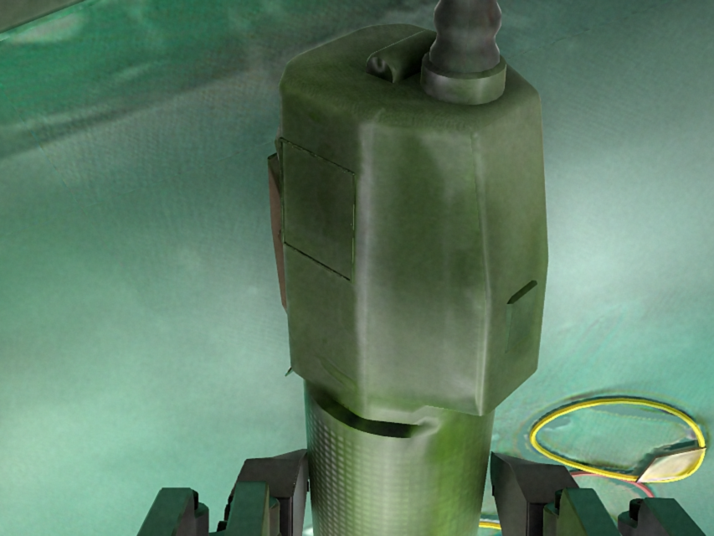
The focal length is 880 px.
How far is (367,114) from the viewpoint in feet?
0.443

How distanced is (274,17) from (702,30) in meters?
0.097

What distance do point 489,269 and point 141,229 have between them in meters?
0.121

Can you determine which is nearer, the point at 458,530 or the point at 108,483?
the point at 458,530

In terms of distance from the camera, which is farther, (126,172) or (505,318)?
(126,172)

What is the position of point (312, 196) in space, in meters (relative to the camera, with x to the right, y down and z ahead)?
(-0.008, -0.012, 0.151)

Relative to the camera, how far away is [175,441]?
0.925 ft

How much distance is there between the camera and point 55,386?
26.9cm

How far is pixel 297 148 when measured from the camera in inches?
5.83

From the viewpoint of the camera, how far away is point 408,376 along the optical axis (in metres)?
0.161

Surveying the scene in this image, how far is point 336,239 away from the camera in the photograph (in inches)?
5.97

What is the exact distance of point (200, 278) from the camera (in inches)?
9.57

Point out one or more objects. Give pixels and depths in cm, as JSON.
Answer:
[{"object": "green electric screwdriver", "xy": [395, 234], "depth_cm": 14.4}]

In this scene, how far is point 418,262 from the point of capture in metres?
0.146

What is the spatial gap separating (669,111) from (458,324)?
0.095 metres

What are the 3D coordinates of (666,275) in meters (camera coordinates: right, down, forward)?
(0.084, 0.002, 0.239)

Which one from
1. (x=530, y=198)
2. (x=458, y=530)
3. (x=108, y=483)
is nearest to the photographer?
(x=530, y=198)

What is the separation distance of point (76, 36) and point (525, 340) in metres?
0.124
